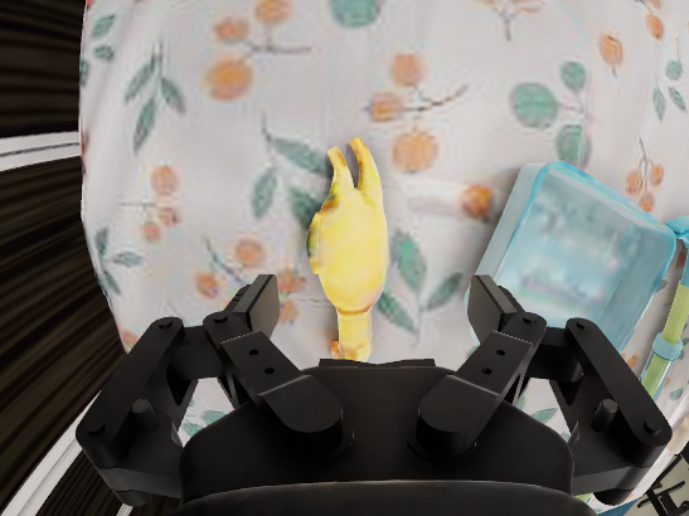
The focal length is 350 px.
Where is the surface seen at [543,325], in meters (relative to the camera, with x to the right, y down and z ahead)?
(0.063, 0.022, 0.097)

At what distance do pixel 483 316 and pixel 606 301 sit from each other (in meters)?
0.178

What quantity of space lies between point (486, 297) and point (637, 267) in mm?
181

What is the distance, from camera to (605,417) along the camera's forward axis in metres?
0.059

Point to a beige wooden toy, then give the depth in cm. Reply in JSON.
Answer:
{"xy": [687, 428], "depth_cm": 24.8}

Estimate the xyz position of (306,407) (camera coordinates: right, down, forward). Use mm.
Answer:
(-7, 28, 62)

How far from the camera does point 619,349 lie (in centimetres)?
19.4

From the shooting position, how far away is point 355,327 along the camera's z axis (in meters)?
0.212

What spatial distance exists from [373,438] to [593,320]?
253 millimetres

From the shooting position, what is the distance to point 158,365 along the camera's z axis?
0.274 ft

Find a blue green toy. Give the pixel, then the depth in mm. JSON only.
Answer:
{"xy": [661, 355], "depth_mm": 213}

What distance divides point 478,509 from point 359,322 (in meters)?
0.187

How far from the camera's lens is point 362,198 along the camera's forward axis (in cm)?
18.2

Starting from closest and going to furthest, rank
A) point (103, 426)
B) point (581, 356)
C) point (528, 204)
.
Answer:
point (103, 426)
point (581, 356)
point (528, 204)

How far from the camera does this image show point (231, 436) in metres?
0.063

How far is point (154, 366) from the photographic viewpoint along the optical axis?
3.22 inches

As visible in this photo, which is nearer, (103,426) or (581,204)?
(103,426)

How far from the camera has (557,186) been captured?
0.194 m

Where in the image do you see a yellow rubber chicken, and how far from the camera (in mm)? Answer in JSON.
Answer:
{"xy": [357, 218], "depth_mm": 179}

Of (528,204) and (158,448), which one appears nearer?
(158,448)
